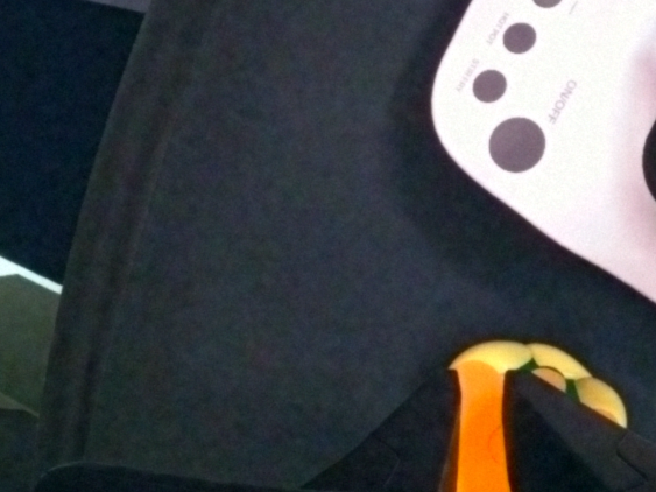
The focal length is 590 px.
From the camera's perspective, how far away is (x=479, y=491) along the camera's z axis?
0.502ft

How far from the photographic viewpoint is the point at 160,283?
0.183 meters

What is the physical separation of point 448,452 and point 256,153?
12.4cm

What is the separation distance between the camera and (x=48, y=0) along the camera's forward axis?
333 millimetres

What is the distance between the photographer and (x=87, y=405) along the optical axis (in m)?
0.191

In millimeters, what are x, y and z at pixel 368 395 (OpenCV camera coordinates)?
(11, 45, 174)

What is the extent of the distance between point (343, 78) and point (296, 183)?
1.33 inches

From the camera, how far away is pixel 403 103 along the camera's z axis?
16.8 cm

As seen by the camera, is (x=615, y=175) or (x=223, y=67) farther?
(x=223, y=67)

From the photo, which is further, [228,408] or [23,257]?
[23,257]

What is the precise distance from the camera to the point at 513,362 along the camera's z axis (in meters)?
0.143

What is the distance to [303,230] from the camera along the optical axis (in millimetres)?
175

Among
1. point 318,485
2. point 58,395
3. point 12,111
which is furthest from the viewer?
point 12,111

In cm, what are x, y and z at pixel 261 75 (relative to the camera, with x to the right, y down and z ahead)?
(-2.1, -5.1, 17.5)

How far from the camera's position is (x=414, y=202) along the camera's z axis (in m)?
0.169

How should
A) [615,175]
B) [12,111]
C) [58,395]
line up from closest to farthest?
[615,175], [58,395], [12,111]

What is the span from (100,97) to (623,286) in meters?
0.293

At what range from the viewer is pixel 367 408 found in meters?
0.175

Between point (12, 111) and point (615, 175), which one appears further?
point (12, 111)

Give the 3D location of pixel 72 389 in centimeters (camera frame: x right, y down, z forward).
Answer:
(-9.0, 5.0, 19.2)

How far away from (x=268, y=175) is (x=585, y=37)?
9.7 cm

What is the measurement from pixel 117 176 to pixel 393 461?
0.148 meters

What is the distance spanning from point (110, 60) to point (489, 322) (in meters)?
0.268
